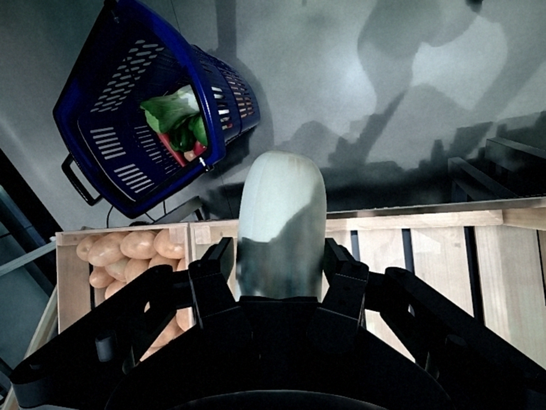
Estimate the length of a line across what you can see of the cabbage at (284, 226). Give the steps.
Actual size ~ 5.1 cm
Edge pixels: (238, 224), (325, 229)
Size in pixels = sqrt((325 - 238)**2 + (229 - 224)**2) = 87 px
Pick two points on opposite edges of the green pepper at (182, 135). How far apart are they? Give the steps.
Actual size ~ 8.7 cm
Edge pixels: (182, 125), (182, 151)
Size in pixels = 151 - 125 = 26 px
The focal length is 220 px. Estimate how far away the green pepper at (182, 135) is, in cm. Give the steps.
Depth = focal length * actual size / size in pixels = 220 * 8.7 / 26 = 73.6 cm
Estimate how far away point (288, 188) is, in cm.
10.9
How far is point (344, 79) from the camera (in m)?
0.601
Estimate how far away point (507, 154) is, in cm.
47.3
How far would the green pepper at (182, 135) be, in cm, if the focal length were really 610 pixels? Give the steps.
Depth = focal length * actual size / size in pixels = 610 * 8.7 / 26 = 204.1 cm
